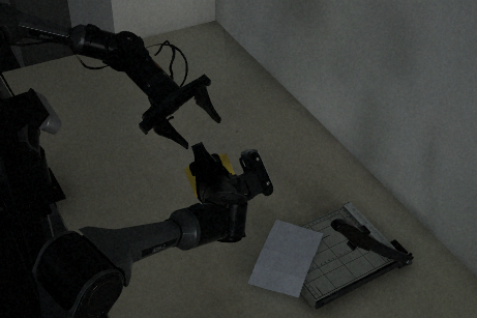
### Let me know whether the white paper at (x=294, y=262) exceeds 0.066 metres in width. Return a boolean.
True

